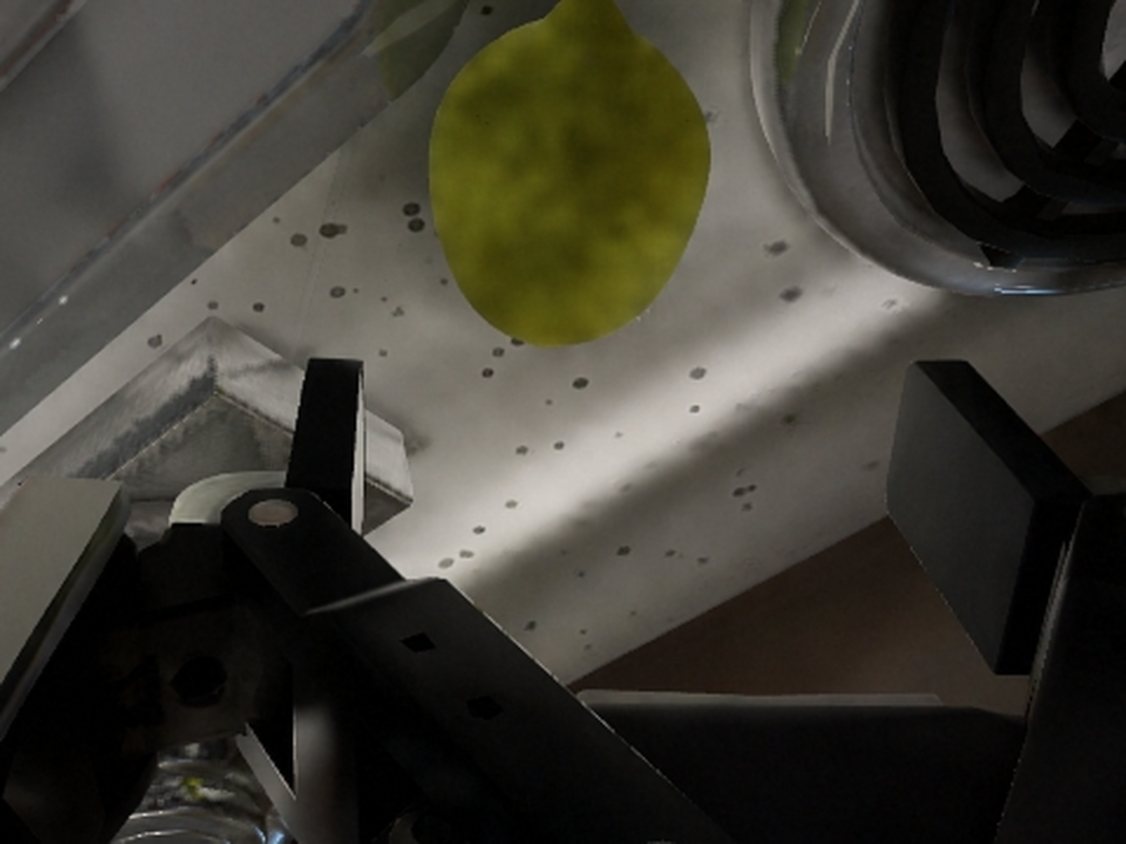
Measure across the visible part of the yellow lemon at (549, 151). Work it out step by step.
Physical span: about 4.3 cm
Edge pixels: (481, 49), (652, 304)
Span in the image = sqrt((652 - 481)^2 + (304 - 49)^2) = 307 px
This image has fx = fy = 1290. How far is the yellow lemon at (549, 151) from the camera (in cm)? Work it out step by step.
Distance from the camera = focal length * physical span / span in the image = 1290 * 4.3 / 307 = 18.1 cm
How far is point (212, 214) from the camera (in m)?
0.207
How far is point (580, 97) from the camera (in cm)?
16.4
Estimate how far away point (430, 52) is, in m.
0.190
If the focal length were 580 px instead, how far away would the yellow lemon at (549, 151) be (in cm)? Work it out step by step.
Distance from the camera = focal length * physical span / span in the image = 580 * 4.3 / 307 = 8.1 cm
